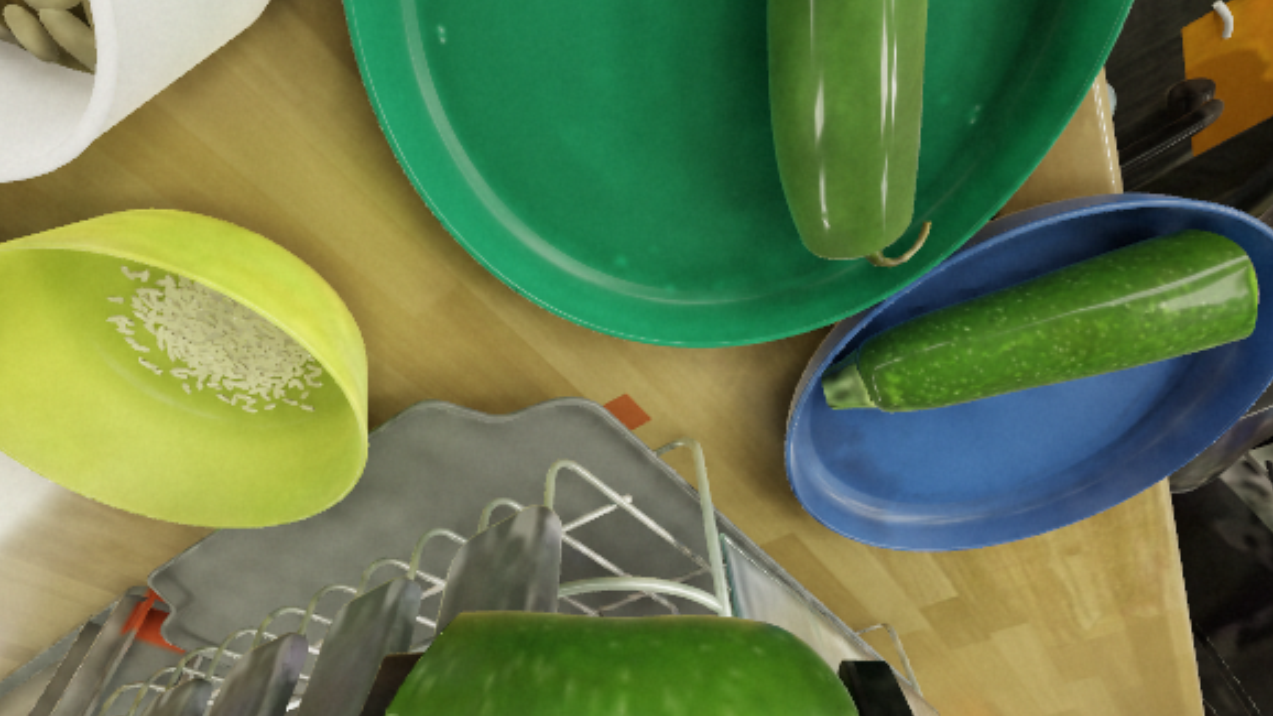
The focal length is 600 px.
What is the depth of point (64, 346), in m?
0.209
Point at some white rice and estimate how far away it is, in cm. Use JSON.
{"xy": [232, 355], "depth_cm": 22.7}
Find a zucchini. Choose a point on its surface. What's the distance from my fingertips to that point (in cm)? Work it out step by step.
Where the fingertips would meet: pixel (638, 669), depth ≈ 10.2 cm
Zucchini: pixel (1007, 331), depth ≈ 19.9 cm
Forward = object depth − fingertip depth = 19.9 − 10.2 = 9.7 cm
Right of the fingertips ≈ 12.3 cm
Down from the fingertips ≈ -6.6 cm
Distance = √(forward² + right² + down²) = √(9.7² + 12.3² + (-6.6)²) = 17.0 cm
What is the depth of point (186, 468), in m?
0.233
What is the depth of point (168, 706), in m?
0.241
